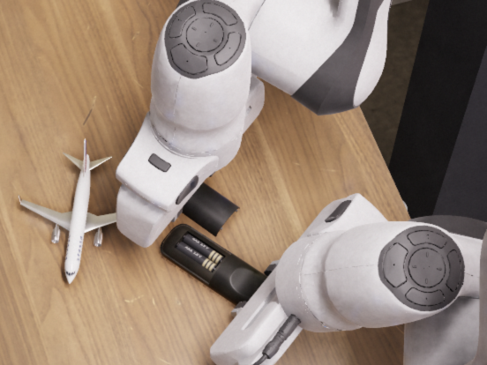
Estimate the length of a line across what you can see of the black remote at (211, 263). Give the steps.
Real size ≈ 4.4 cm
Edges: (200, 281), (223, 246)
Size in pixels = √((223 - 200)² + (281 - 246)²) = 42 px
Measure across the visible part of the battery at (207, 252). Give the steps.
Real size ≈ 4.5 cm
Edges: (184, 237), (221, 261)
Size in pixels = √((221 - 184)² + (261 - 237)²) = 44 px
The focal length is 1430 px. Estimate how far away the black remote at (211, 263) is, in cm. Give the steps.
Depth = focal length × real size / size in pixels = 1430 × 4.4 / 42 = 149.8 cm
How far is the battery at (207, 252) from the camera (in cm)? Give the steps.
Depth = focal length × real size / size in pixels = 1430 × 4.5 / 44 = 146.2 cm
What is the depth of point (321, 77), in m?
1.24
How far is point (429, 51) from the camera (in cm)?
193.4
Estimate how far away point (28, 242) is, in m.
1.45
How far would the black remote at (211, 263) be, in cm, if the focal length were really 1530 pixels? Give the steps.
Depth = focal length × real size / size in pixels = 1530 × 4.4 / 42 = 160.3 cm
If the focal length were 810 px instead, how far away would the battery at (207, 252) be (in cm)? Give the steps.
Depth = focal length × real size / size in pixels = 810 × 4.5 / 44 = 82.8 cm
